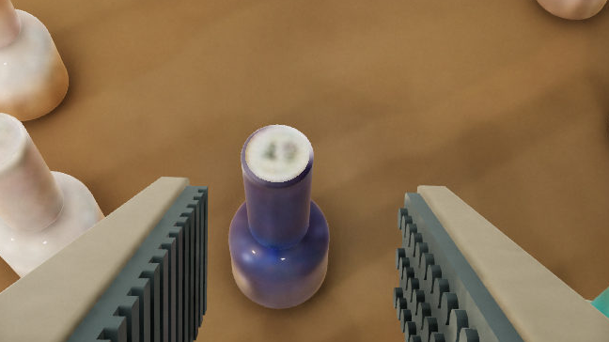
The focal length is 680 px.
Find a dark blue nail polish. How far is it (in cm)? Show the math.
Location: (274, 272)
Edges: (230, 255), (327, 253)
Size in the image = sqrt((327 - 230)^2 + (255 - 253)^2) = 97 px
Actual size: about 2.7 cm
Depth = focal length * actual size / size in the image = 680 * 2.7 / 97 = 18.9 cm
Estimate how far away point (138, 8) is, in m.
0.267
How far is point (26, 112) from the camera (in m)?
0.233
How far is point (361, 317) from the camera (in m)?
0.209
